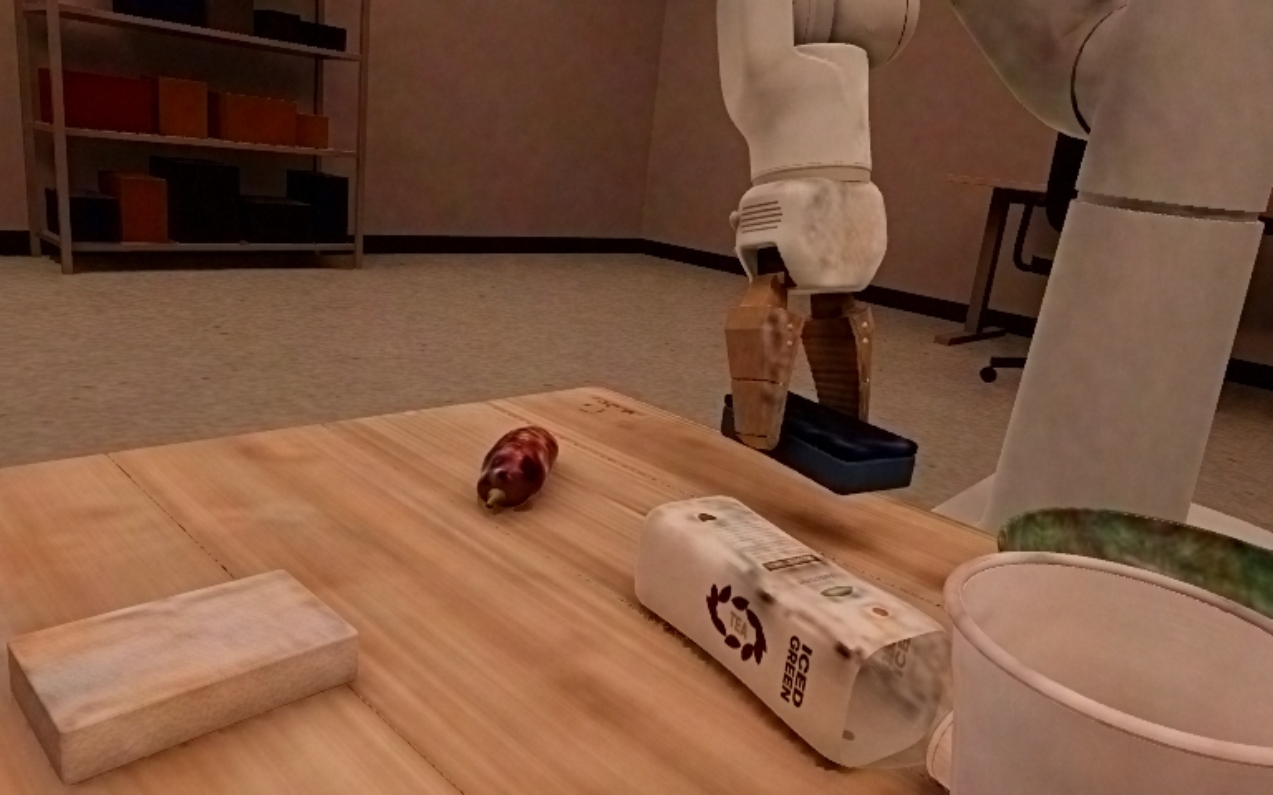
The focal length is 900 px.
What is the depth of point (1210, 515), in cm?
113.5
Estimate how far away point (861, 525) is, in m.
0.640
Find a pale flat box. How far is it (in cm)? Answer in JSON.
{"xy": [219, 640], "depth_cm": 37.5}
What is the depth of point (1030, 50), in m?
0.874
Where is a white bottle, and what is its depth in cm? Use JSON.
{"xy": [885, 663], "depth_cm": 35.6}
